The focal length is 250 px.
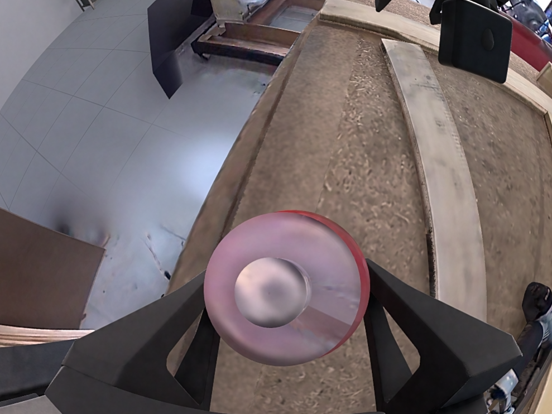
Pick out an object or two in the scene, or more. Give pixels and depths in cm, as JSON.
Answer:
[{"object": "light wooden plank", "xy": [447, 172], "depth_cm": 27.3}]

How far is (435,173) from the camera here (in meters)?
0.273

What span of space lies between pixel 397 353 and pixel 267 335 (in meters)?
0.060

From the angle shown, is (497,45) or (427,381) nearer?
(427,381)

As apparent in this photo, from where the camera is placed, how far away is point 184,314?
2.70 inches

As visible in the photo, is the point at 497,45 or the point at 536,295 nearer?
the point at 497,45

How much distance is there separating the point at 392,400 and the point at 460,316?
39 mm

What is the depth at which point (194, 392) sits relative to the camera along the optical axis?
0.246ft

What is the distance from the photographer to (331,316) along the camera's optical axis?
0.059 meters

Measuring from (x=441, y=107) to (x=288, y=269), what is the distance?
0.388 metres

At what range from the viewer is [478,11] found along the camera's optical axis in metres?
0.072

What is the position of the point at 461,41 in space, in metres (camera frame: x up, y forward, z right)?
(0.085, 0.085, 0.095)

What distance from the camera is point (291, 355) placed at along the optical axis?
0.187 feet

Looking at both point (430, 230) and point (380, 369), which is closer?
point (380, 369)

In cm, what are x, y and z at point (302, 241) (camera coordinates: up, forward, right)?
(-0.9, 6.5, 0.7)

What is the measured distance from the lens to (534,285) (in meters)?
0.201

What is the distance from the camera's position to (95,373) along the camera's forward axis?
0.035 m

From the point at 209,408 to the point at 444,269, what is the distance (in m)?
0.273
